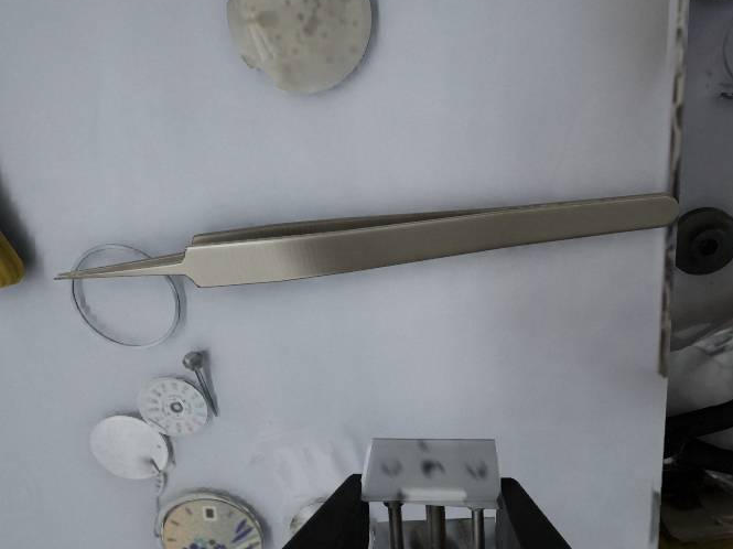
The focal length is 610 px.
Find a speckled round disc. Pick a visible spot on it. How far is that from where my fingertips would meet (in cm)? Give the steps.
Where the fingertips would meet: pixel (432, 501), depth ≈ 11.3 cm
Speckled round disc: pixel (293, 11), depth ≈ 11.7 cm
Forward = object depth - fingertip depth = 11.7 - 11.3 = 0.4 cm
Right of the fingertips ≈ -2.7 cm
Down from the fingertips ≈ -9.3 cm
Distance = sqrt(forward^2 + right^2 + down^2) = sqrt(0.4^2 + (-2.7)^2 + (-9.3)^2) = 9.7 cm
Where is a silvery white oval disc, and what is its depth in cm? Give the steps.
Pixel: (140, 460)
Edge pixels: (98, 423), (160, 471)
Apparent size = sqrt((160 - 98)^2 + (471 - 423)^2) = 78 px
Physical size ≈ 2.1 cm
Depth = focal length * physical size / apparent size = 610 * 2.1 / 78 = 16.4 cm
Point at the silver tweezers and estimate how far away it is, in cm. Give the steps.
Pixel: (394, 247)
Edge pixels: (60, 279), (677, 202)
Apparent size = sqrt((677 - 60)^2 + (279 - 202)^2) = 622 px
Physical size ≈ 13.5 cm
Depth = focal length * physical size / apparent size = 610 * 13.5 / 622 = 13.2 cm
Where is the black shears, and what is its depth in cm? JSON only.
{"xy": [710, 460], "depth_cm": 32.2}
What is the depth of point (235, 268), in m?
0.130
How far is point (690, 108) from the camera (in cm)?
28.9
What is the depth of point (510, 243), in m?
0.130
